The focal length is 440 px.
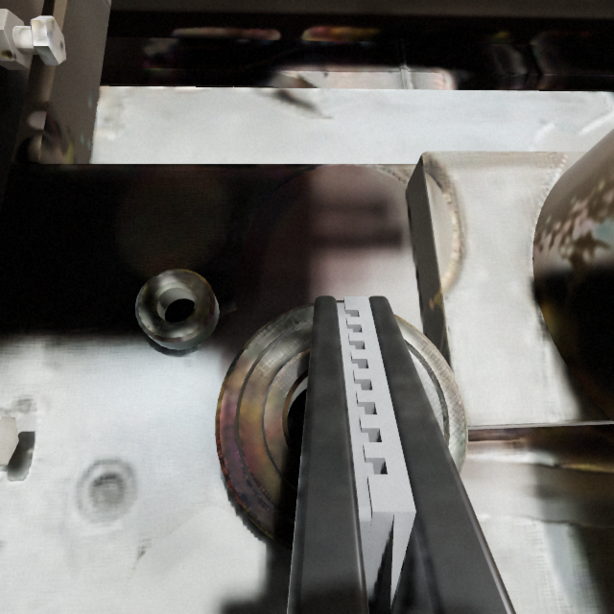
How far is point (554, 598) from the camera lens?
98 millimetres

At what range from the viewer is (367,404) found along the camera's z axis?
5.3cm

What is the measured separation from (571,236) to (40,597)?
135 mm

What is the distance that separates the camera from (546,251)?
0.335 feet

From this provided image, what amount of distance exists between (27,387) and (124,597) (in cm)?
5.2

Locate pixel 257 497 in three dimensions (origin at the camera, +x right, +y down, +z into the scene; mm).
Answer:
(-9, 35, 81)

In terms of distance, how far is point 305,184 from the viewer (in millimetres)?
129

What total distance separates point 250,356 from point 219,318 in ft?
0.093

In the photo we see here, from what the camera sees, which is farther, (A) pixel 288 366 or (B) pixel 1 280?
(B) pixel 1 280

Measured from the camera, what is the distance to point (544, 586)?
0.099 m

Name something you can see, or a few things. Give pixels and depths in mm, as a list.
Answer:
- small round nut (179,284): 107 mm

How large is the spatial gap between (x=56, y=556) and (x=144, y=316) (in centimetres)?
5.5

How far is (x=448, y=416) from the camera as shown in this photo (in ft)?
0.287

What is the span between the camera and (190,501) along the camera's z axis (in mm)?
100

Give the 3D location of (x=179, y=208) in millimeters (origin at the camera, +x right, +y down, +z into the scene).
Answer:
(-36, -28, 124)

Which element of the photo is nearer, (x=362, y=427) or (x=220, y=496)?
(x=362, y=427)

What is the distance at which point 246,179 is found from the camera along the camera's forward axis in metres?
0.128

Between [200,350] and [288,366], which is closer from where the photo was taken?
[288,366]
